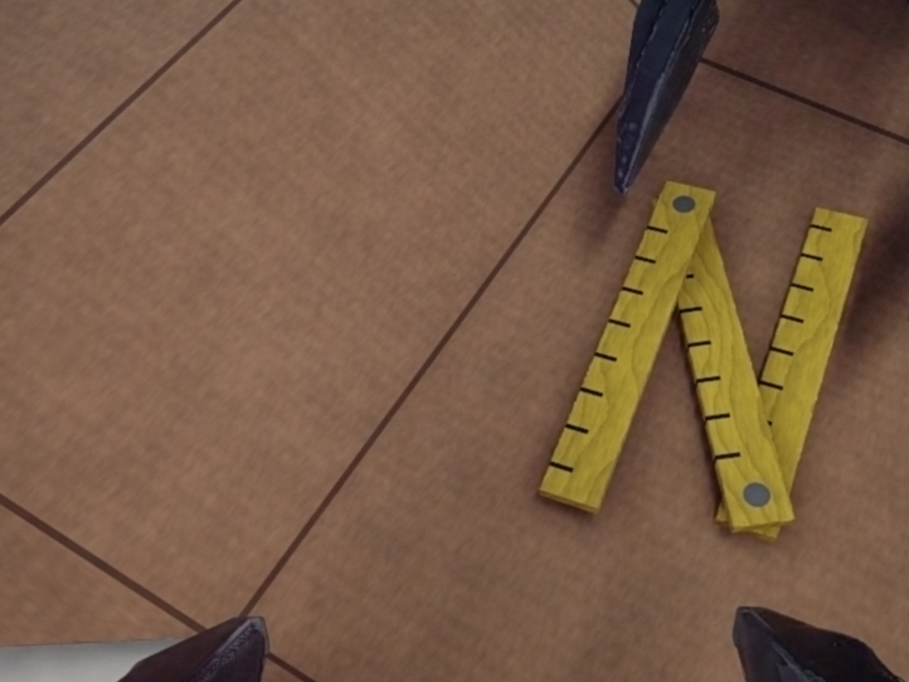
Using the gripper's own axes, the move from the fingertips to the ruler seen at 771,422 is 7.1 cm to the right, 3.1 cm down and 12.4 cm forward.
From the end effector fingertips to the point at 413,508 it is 12.2 cm.
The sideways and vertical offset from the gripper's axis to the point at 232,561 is 7.1 cm to the left and 5.5 cm down.
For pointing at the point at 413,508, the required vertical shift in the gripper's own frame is down.
